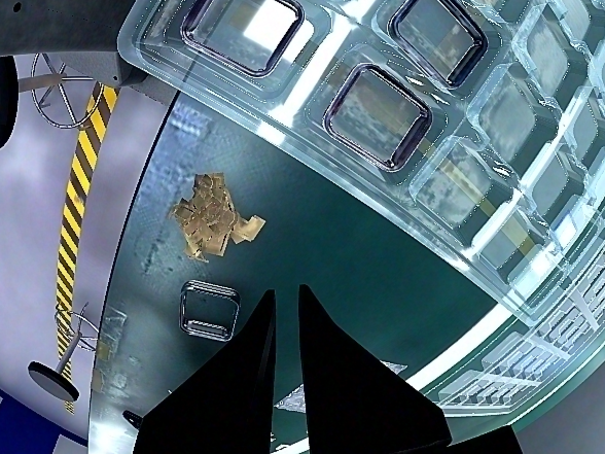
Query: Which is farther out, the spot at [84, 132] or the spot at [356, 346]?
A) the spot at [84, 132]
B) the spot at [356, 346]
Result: A) the spot at [84, 132]
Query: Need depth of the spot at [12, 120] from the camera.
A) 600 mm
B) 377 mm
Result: B) 377 mm
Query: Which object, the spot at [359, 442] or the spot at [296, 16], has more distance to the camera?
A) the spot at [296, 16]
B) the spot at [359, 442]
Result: A) the spot at [296, 16]
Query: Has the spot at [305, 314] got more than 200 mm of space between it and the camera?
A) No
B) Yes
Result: A) No
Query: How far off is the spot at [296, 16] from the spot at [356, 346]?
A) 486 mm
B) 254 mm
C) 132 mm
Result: C) 132 mm
